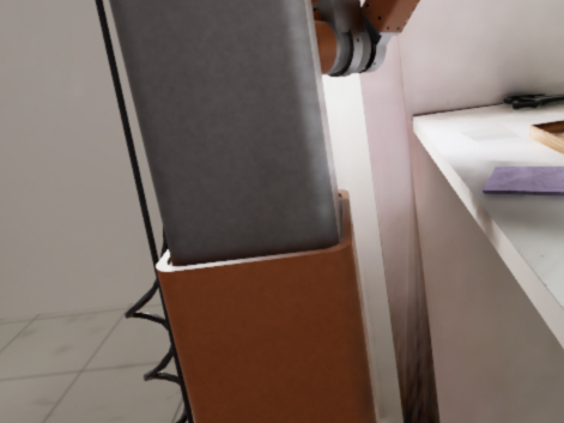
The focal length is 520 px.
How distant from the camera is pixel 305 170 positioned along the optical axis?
0.34 m

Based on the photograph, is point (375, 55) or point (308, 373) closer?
point (308, 373)

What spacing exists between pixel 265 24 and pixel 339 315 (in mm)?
200

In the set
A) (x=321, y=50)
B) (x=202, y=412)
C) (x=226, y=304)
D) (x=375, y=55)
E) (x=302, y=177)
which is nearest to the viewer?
(x=302, y=177)

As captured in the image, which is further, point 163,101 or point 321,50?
point 321,50

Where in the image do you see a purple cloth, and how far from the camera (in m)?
(533, 186), 0.459 m

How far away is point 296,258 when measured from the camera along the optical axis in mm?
357

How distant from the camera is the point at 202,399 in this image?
403mm

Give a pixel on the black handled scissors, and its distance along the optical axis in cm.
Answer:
(521, 104), 78.2 cm

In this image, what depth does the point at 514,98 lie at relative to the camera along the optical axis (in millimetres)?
829

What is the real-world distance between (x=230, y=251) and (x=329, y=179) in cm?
8.5

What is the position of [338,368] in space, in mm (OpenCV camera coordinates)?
(41, 112, 383)

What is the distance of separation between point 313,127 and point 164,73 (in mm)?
100

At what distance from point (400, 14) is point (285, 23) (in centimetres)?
33.9

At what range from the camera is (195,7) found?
0.32 metres

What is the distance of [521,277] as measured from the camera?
1.174 feet

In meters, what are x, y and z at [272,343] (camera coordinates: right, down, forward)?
(-0.006, 0.093, 0.382)

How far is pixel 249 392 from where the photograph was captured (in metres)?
0.40

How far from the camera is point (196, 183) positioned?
0.36 metres
